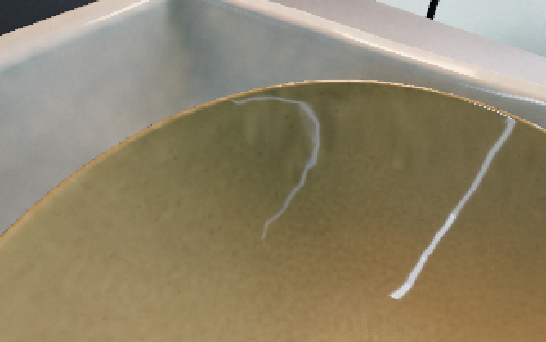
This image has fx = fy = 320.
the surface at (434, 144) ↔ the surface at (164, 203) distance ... 11.6 centimeters
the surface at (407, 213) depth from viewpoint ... 14.8 centimeters
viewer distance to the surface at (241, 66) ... 26.4 centimeters
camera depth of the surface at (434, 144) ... 14.0 centimeters
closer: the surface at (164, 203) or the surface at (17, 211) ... The surface at (164, 203)
